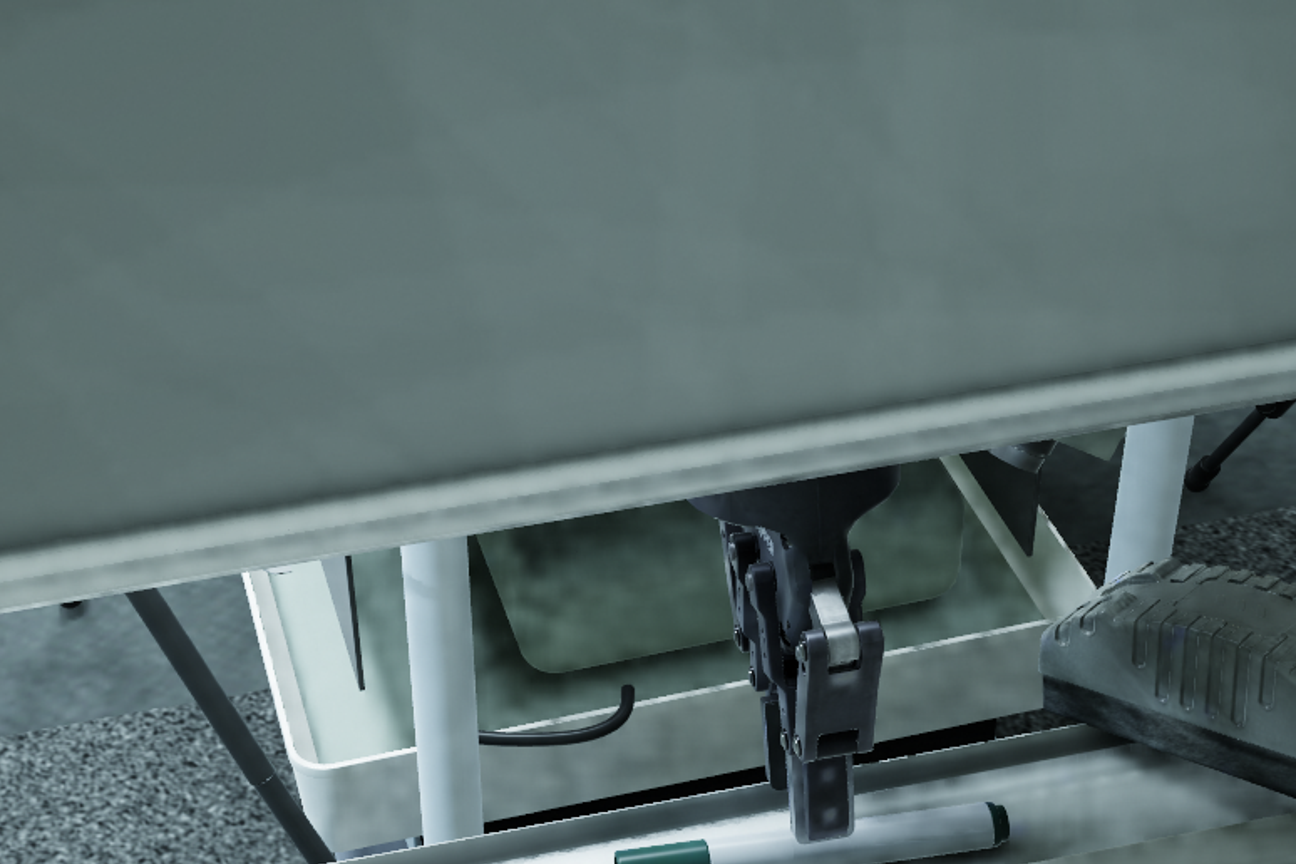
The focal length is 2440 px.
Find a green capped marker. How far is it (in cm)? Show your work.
Pixel: (766, 848)
Opposite edges: (711, 862), (1009, 821)
Span in pixels = √((1009 - 711)² + (862 - 821)²) = 301 px
True span ≈ 11.0 cm
Depth = focal length × true span / span in pixels = 2440 × 11.0 / 301 = 89.2 cm
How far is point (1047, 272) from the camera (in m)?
0.702
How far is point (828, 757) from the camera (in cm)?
82.4
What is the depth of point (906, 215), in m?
0.679
